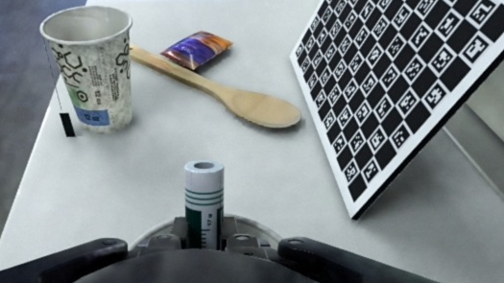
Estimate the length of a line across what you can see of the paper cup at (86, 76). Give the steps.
Real size ≈ 13.2 cm
Edge pixels: (86, 5), (86, 130)
Apparent size = 130 - 5 = 125 px
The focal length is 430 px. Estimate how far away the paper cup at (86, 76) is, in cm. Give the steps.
Distance from the camera = focal length * real size / apparent size = 430 * 13.2 / 125 = 45.4 cm
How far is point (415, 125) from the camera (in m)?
0.331
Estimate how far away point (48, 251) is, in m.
0.355
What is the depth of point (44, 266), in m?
0.126
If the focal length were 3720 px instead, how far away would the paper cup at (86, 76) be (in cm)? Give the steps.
Distance from the camera = focal length * real size / apparent size = 3720 * 13.2 / 125 = 392.8 cm
